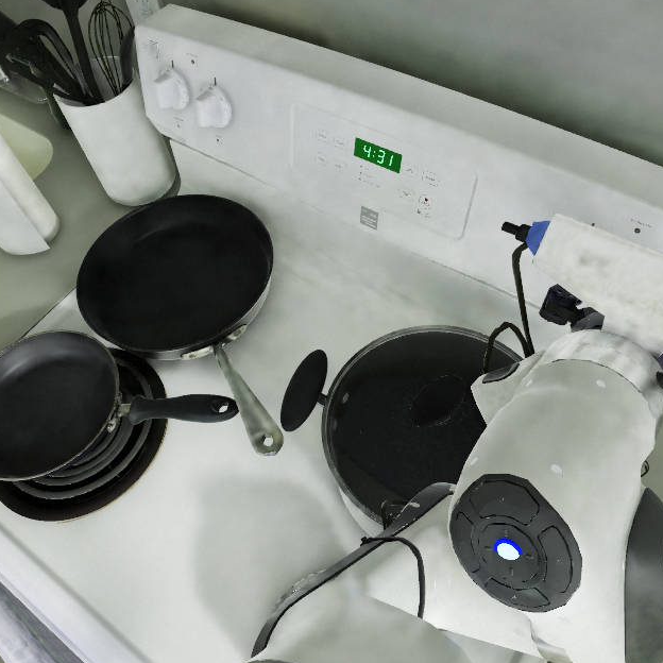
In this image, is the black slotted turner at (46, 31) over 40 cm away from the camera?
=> yes
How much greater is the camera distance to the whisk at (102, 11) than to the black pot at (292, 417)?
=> The whisk at (102, 11) sits 16.5 cm further back.
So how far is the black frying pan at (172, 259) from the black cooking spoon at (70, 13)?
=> 35.9 cm or so.
